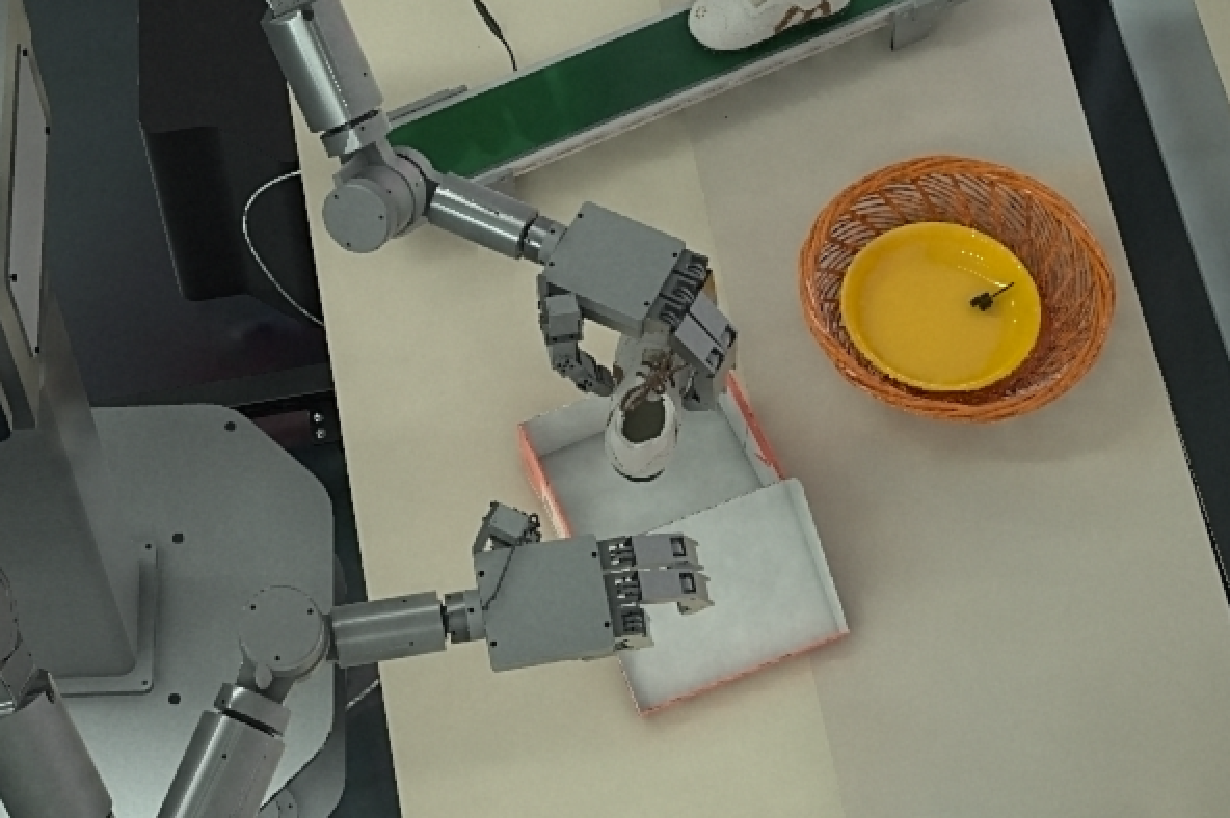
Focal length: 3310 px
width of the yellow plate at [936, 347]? About 0.20 meters
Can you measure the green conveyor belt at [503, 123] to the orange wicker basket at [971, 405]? About 0.55 meters
